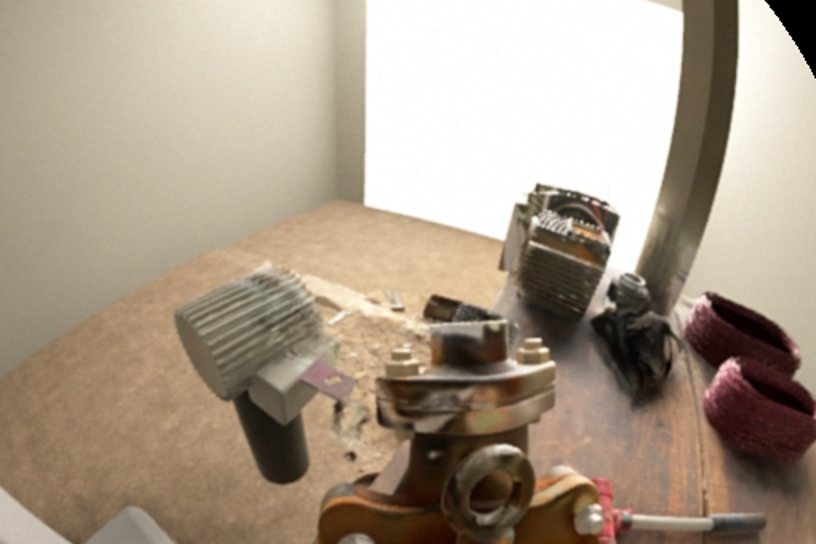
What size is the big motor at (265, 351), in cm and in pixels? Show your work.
Actual size ~ 35.3 cm
Edge pixels: (230, 281), (296, 414)
Size in pixels = sqrt((296 - 230)**2 + (414 - 281)**2) = 148 px
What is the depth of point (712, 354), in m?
0.408
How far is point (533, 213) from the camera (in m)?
0.576
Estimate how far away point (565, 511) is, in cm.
11.4
